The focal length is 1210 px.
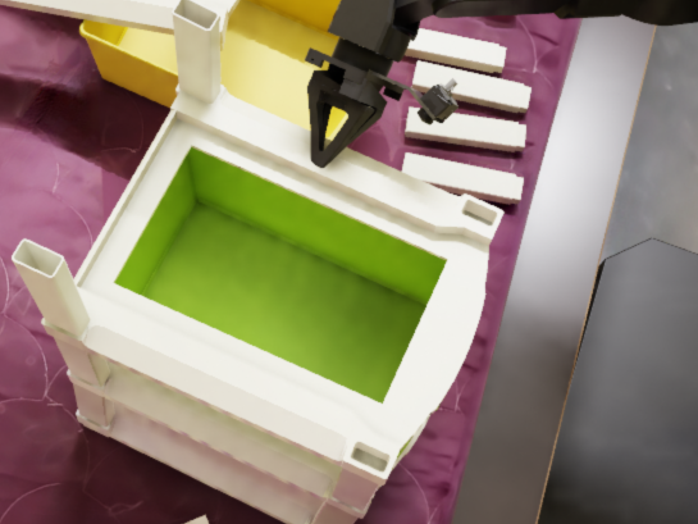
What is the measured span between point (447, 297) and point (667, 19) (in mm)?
378

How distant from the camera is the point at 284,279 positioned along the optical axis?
1.332 metres

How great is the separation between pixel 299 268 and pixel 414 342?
251mm

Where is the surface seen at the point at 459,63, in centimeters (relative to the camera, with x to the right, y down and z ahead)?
(15.2, -27.5, 166.9)

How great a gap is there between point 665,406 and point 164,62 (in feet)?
2.916

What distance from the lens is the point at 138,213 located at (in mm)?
1156

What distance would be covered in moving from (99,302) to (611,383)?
95.3cm

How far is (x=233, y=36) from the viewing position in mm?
1650

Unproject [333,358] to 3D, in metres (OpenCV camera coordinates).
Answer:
(-0.017, 0.103, 1.306)

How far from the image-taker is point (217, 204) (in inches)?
53.05

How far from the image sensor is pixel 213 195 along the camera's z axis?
1.333 metres

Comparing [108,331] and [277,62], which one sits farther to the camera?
[277,62]

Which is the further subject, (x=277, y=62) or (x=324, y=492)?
(x=277, y=62)

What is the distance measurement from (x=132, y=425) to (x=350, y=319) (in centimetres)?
30.0

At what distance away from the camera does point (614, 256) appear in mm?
1882

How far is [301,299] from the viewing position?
52.21 inches

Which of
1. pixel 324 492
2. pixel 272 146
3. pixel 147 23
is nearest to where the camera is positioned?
pixel 272 146

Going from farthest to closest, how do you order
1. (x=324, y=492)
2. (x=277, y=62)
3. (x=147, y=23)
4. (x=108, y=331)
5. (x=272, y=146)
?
(x=277, y=62), (x=147, y=23), (x=324, y=492), (x=272, y=146), (x=108, y=331)

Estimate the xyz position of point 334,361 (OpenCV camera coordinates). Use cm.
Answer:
(-1.5, 10.7, 130.5)

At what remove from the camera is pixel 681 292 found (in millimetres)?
1873

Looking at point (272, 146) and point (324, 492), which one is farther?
point (324, 492)

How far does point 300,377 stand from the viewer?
3.629 feet

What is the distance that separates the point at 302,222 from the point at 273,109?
0.374 m
